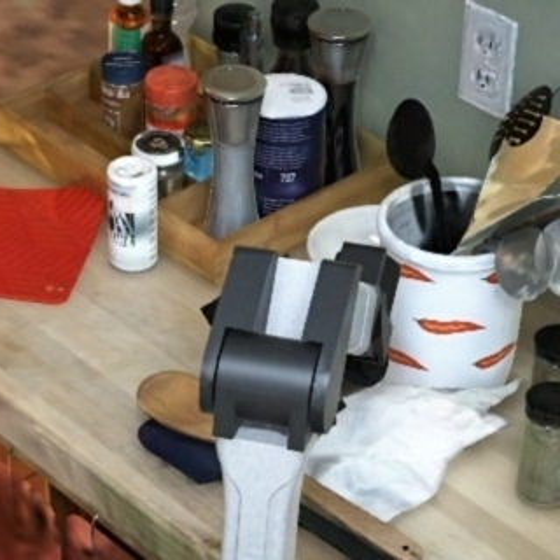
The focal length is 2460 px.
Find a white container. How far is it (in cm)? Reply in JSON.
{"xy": [133, 188], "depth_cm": 241.3}
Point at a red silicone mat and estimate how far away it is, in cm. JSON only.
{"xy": [51, 252], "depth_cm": 249.8}
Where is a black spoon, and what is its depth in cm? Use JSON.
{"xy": [413, 146], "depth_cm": 234.8}
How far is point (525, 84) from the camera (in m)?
2.38
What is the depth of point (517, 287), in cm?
213.0
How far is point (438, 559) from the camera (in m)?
2.11
